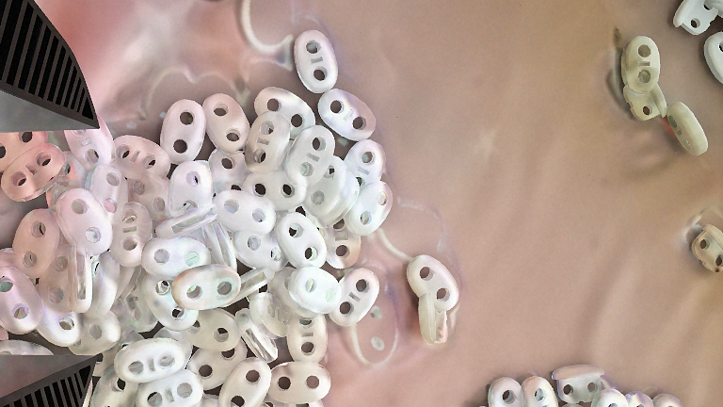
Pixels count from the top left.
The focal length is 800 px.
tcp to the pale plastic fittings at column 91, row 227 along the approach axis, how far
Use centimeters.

7.8 cm

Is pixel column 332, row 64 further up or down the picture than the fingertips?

up

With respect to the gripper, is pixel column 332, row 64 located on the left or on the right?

right

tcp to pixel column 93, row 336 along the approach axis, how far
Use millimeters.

82 mm

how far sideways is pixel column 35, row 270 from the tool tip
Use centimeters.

left by 4.7 cm

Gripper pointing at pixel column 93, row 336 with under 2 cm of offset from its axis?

no

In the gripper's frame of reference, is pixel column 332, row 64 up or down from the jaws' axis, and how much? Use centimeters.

up by 6.4 cm

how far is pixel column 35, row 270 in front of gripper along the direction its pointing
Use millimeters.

75 mm

